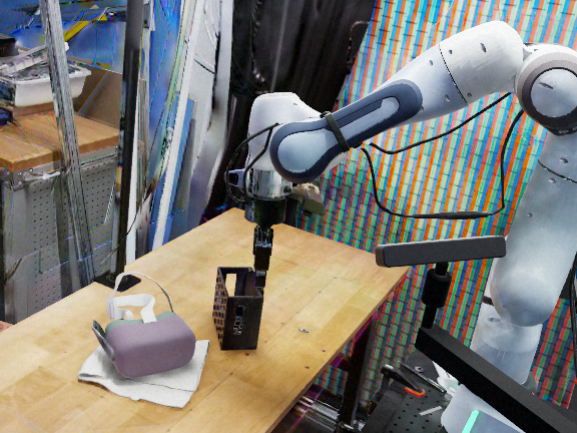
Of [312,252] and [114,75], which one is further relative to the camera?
[114,75]

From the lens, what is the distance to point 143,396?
4.328 ft

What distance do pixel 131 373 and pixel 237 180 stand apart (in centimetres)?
42.3

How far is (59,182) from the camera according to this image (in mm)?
2322

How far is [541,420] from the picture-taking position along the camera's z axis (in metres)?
0.779

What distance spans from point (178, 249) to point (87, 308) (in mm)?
382

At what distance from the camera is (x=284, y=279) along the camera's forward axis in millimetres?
1836

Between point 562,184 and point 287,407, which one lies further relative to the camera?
point 287,407

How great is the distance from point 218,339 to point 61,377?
1.103 ft

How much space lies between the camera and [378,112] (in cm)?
107.0

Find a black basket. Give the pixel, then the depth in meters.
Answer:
(241,312), 1.621 meters

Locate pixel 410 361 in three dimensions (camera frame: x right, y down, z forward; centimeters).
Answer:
(28.0, 33.3, 160.0)

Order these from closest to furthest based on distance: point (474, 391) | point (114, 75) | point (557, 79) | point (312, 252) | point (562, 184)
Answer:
point (474, 391), point (557, 79), point (562, 184), point (312, 252), point (114, 75)

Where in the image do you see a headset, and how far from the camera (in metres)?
(146, 338), 1.334 metres

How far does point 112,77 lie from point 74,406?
1699mm

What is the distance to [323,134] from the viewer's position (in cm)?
109.2

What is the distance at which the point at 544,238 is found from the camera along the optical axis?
1093 mm

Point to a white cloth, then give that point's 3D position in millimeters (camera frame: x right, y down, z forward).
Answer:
[180, 379], at (-211, 319, 1374)

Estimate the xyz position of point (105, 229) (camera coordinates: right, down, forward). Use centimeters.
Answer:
(-67.6, 4.6, 259.8)

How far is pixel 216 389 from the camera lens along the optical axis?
54.24 inches
